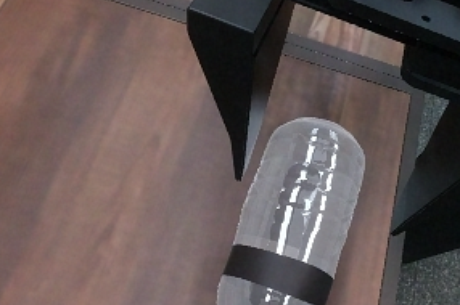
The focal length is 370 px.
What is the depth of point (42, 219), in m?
0.227
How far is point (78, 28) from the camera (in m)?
0.268
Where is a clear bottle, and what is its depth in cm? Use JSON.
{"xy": [295, 294], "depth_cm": 17.8}
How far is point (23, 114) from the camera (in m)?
0.245
